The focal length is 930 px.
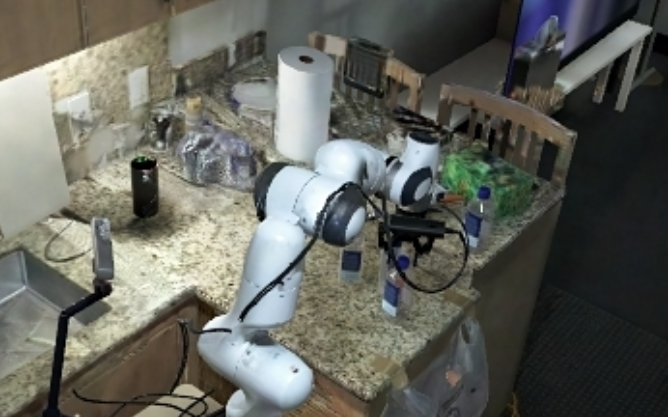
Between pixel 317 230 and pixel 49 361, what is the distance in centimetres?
88.6

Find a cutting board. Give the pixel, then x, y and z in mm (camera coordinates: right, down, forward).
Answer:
(4, 149), at (-861, -154, 2438)

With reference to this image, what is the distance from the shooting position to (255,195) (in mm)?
1693

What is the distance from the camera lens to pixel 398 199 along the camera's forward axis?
2.004 meters

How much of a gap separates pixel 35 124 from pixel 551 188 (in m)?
1.452

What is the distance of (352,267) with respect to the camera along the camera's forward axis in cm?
239.8

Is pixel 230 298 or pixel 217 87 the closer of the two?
pixel 230 298

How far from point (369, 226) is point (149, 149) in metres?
0.795

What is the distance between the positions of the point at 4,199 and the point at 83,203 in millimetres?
250

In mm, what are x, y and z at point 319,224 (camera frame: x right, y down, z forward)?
(-25, 29, 1606)

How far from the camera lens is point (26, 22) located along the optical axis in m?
2.007

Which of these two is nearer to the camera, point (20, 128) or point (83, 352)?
point (83, 352)

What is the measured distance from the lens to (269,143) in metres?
2.782

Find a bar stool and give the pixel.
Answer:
(483, 99)

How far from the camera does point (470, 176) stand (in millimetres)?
2555

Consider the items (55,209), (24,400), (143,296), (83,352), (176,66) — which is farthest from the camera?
(176,66)

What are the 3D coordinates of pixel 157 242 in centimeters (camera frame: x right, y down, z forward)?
(-48.3, 9.3, 253.8)

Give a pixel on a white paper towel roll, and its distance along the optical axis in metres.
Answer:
(296, 70), 2.564 metres

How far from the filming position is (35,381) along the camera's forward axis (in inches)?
82.15

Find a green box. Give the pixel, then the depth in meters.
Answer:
(470, 168), 2.571 meters

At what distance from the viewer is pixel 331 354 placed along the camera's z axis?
2222 millimetres
